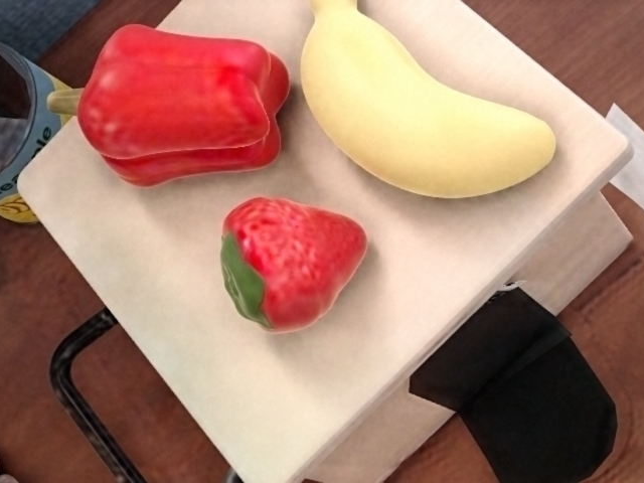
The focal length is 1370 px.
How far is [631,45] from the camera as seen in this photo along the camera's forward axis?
20.08 inches

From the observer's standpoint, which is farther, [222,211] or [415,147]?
[222,211]

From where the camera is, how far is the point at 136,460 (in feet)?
1.78

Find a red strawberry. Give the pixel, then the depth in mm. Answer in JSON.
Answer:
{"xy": [282, 252], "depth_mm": 384}

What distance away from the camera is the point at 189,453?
535mm

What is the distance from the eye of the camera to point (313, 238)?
0.39 m

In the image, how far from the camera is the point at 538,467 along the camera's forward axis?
48.2 centimetres

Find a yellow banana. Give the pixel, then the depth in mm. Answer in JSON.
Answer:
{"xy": [478, 147], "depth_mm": 385}

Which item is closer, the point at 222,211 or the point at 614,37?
the point at 222,211

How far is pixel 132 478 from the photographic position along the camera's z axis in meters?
0.49

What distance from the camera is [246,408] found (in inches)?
16.45

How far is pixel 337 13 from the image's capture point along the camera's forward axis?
16.42 inches

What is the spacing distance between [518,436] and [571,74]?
0.448ft

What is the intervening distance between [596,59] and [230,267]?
0.628 feet

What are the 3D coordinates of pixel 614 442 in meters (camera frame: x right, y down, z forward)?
(0.101, 0.069, 0.475)

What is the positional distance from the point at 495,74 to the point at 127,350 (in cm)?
21.5

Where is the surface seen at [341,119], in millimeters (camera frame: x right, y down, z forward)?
(6, -35, 398)

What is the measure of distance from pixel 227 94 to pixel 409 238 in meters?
0.07

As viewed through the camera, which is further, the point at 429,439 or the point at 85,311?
the point at 85,311

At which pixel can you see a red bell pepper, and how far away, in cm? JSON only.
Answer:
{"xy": [193, 127], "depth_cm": 40.9}
